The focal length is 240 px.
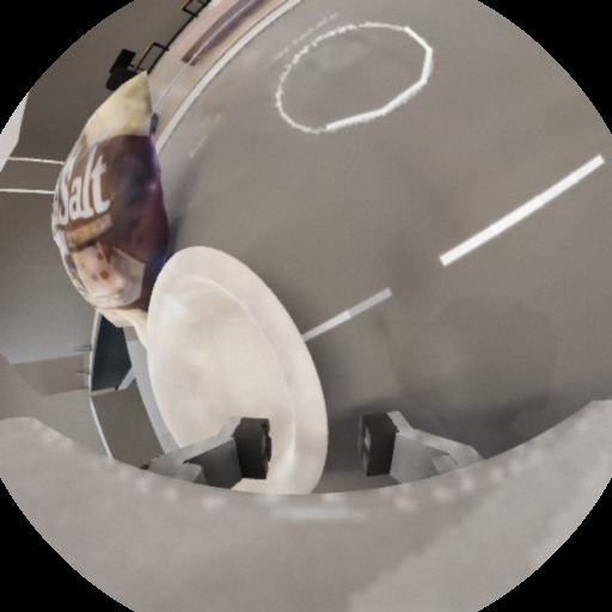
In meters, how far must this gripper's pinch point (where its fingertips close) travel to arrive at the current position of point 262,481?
0.054

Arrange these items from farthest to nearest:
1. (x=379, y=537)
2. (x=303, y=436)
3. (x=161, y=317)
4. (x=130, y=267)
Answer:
(x=130, y=267) > (x=161, y=317) > (x=303, y=436) > (x=379, y=537)

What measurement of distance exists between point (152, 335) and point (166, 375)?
0.032 metres

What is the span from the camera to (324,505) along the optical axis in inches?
1.18

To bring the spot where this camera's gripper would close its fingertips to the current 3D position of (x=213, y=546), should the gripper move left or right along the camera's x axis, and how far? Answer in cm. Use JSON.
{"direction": "left", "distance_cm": 1.6}

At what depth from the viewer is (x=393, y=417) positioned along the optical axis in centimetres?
7.4

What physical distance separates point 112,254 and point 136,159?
7.9cm

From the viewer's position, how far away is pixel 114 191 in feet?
0.411

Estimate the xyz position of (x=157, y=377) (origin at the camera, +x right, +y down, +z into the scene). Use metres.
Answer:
(-0.109, 0.052, 0.149)

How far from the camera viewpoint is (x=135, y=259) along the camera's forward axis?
0.172 metres

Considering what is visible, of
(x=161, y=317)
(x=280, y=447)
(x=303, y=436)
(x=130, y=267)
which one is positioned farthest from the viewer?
(x=130, y=267)

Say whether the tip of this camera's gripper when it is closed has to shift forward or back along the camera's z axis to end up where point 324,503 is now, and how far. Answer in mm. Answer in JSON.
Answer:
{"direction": "back", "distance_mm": 53}

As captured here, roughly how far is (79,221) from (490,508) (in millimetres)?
254

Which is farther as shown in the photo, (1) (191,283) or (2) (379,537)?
(1) (191,283)

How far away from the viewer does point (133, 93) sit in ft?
0.303

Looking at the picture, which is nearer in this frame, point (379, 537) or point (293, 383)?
point (379, 537)

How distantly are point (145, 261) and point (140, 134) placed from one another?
0.358 feet

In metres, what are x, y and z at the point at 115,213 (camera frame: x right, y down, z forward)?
(-0.147, -0.071, 0.136)

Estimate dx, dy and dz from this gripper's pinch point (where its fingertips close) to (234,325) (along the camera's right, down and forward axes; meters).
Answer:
(-0.051, -0.035, 0.072)

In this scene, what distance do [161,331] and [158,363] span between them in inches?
1.00

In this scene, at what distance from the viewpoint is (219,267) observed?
0.096 m

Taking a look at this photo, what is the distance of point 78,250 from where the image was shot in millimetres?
138

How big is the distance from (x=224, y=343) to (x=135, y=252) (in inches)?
4.49

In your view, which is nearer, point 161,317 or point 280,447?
point 280,447

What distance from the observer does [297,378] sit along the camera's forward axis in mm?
78

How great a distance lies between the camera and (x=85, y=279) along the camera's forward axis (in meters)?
0.159

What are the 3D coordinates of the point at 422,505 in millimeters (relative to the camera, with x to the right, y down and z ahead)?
(18, 31, 26)
